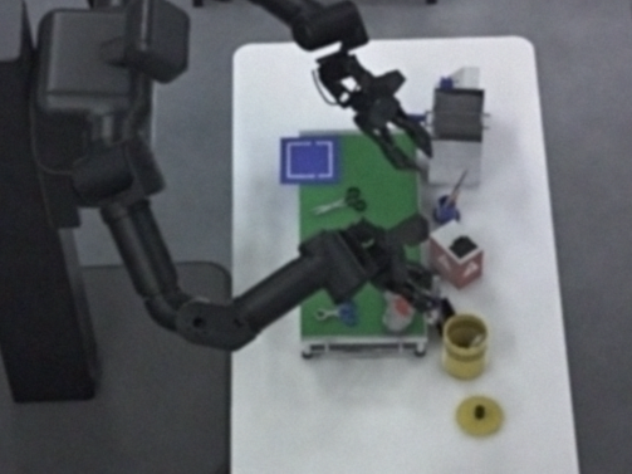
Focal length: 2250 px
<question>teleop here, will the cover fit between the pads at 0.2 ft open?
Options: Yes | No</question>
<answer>No</answer>
